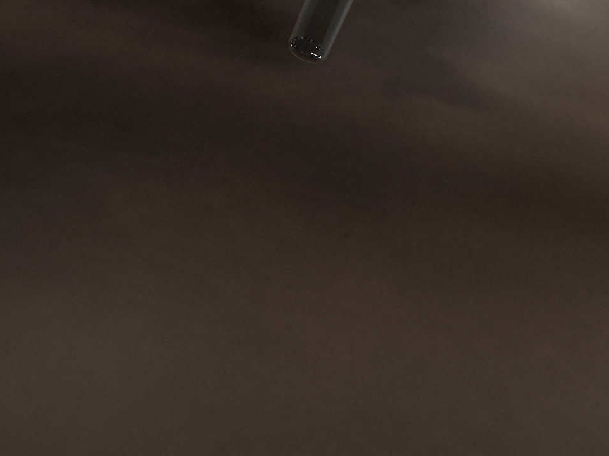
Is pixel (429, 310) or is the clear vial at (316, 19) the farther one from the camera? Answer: The clear vial at (316, 19)
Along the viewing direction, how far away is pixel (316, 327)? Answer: 10.2 inches
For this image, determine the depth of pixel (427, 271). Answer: 12.1 inches
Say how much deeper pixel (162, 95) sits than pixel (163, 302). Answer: 3.3 inches
